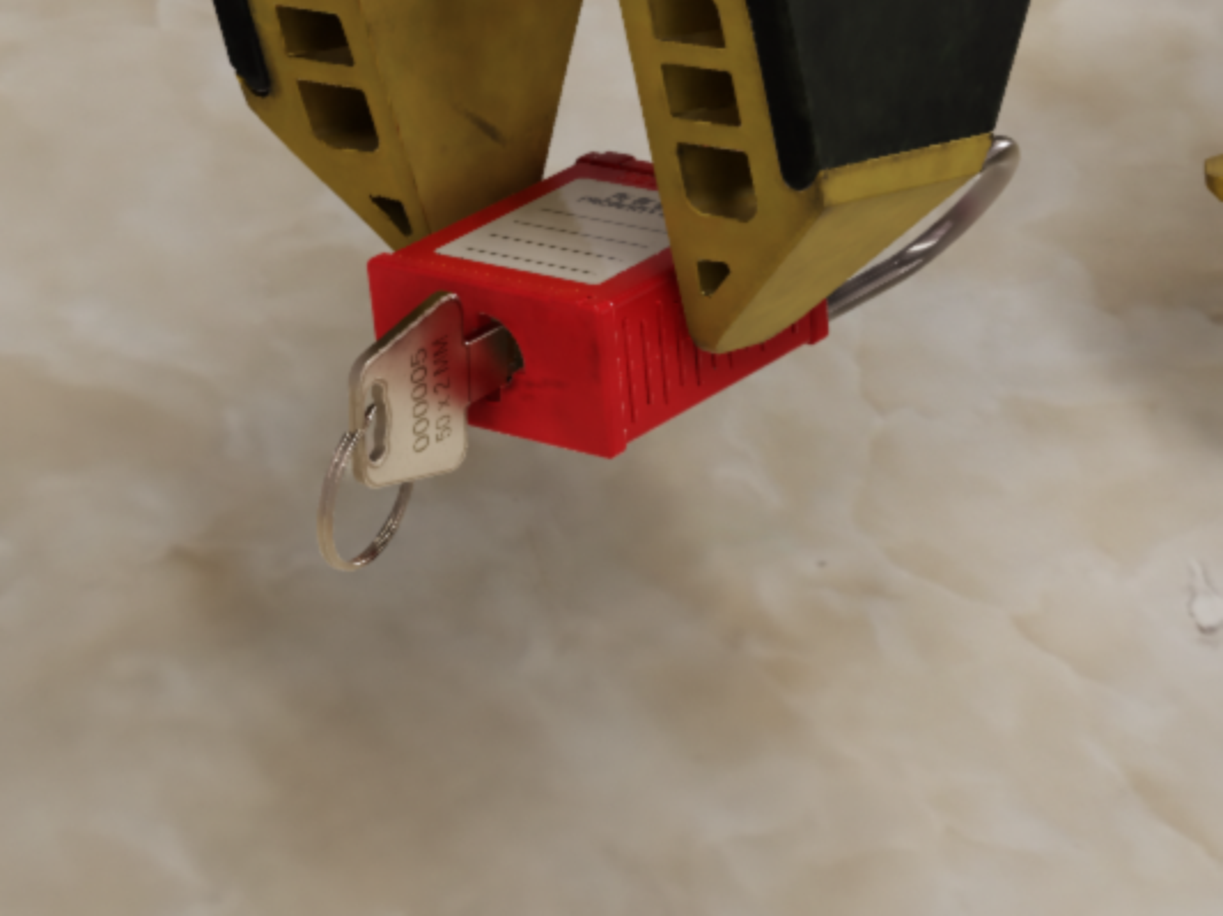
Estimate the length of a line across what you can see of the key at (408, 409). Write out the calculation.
True span ≈ 3.4 cm
Endpoints: (323, 555), (463, 317)
Span in the image = √((463 − 323)² + (555 − 317)²) = 276 px
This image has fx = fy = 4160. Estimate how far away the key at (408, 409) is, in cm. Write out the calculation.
Distance = focal length × true span / span in the image = 4160 × 3.4 / 276 = 51.2 cm
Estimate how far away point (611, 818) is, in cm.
59.4
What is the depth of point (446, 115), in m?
0.532
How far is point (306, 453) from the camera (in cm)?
65.8
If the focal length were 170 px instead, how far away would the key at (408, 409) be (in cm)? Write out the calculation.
Distance = focal length × true span / span in the image = 170 × 3.4 / 276 = 2.1 cm
